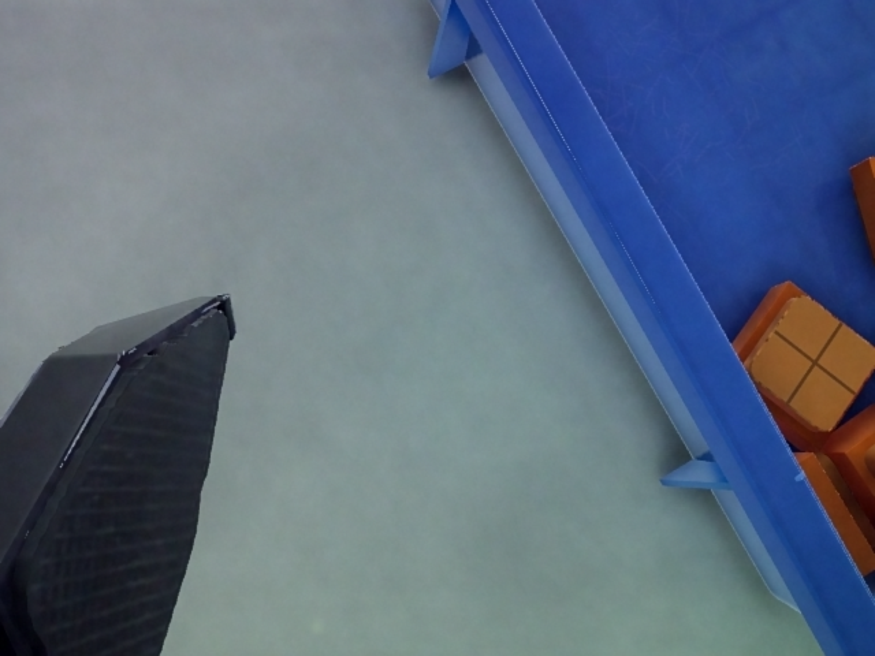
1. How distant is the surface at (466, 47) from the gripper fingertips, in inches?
5.7 inches
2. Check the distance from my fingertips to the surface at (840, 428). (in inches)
6.4 inches
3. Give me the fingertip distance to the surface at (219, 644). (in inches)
5.9 inches
